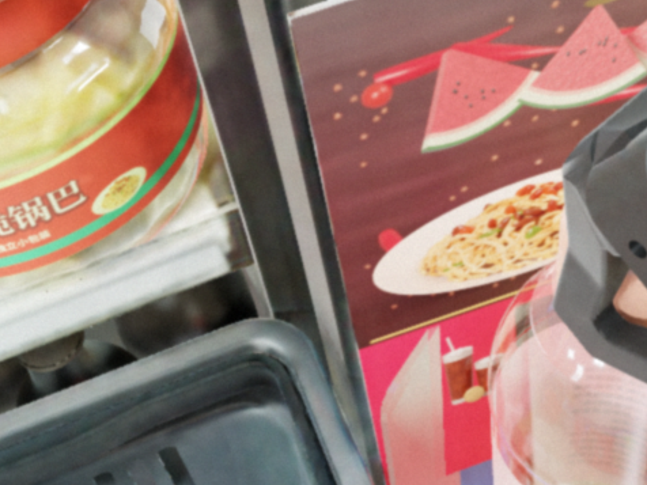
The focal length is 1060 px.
<question>Depth reading at the point at (488, 99)?</question>
<answer>0.273 meters.</answer>
<question>Distance from camera to the point at (70, 196) minus distance to the point at (473, 34): what is it?</question>
<answer>0.121 meters.</answer>
<question>Give me the range from the camera to the point at (222, 318).</question>
<answer>0.584 meters.</answer>
<question>What's nearer the camera in this picture, the point at (445, 329) or the point at (169, 385)?</question>
<answer>The point at (445, 329).</answer>
